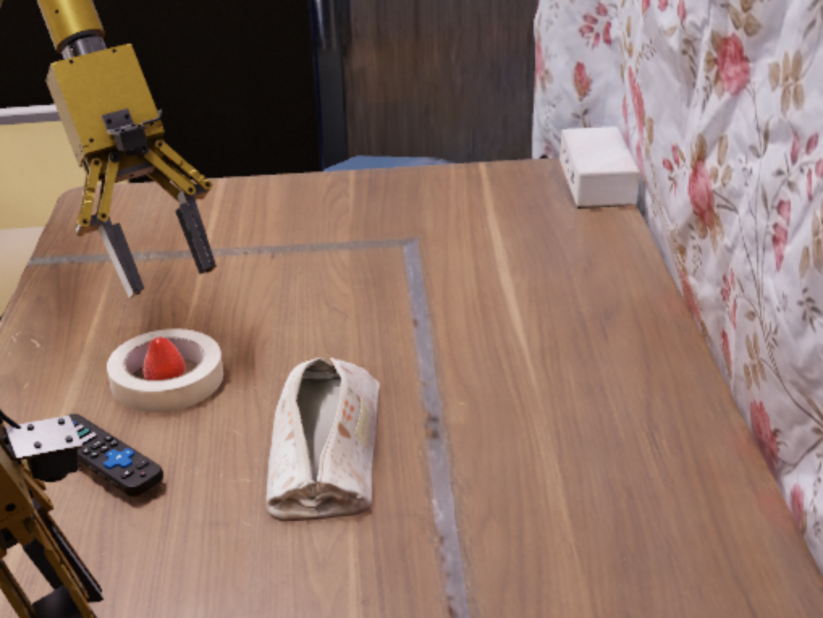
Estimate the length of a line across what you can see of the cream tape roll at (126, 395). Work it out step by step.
True size ≈ 11.0 cm
Edges: (109, 378), (221, 362)
Size in pixels = sqrt((221 - 109)^2 + (378 - 362)^2) = 113 px
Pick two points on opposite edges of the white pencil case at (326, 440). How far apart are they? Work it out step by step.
True size ≈ 9.2 cm
Edges: (271, 436), (374, 444)
Size in pixels = sqrt((374 - 271)^2 + (444 - 436)^2) = 103 px
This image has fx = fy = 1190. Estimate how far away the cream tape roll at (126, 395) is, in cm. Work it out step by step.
Distance from the camera = focal length * true size / size in pixels = 1190 * 11.0 / 113 = 115.8 cm
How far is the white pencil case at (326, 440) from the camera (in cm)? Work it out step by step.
Distance from the camera = focal length * true size / size in pixels = 1190 * 9.2 / 103 = 106.3 cm
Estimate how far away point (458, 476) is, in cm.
102.0
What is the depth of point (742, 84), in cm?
95.0
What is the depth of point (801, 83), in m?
0.850
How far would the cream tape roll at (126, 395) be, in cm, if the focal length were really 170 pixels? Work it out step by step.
Distance from the camera = focal length * true size / size in pixels = 170 * 11.0 / 113 = 16.5 cm
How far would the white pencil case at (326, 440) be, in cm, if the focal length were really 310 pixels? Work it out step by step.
Distance from the camera = focal length * true size / size in pixels = 310 * 9.2 / 103 = 27.7 cm
